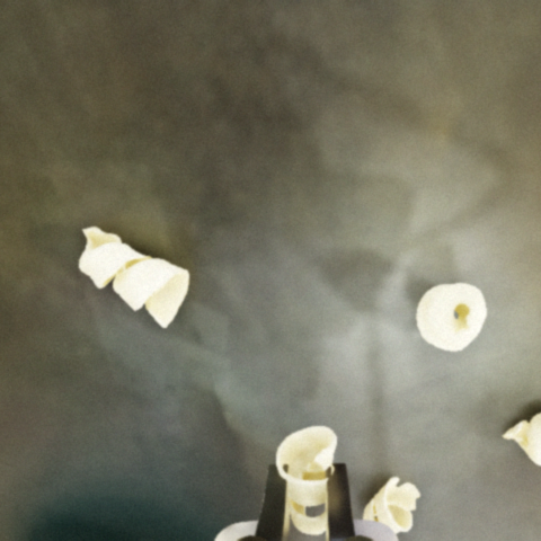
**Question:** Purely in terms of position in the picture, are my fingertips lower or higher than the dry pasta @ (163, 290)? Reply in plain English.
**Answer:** In the picture, the fingertips appear lower than the dry pasta @ (163, 290).

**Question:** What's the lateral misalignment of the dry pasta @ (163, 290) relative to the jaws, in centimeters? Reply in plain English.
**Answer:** Lining my fingers up with the dry pasta @ (163, 290) takes a sideways move of 5.4cm left.

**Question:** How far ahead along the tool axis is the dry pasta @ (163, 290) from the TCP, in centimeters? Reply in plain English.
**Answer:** To be level with the dry pasta @ (163, 290), the gripper must still advance 1.5cm.

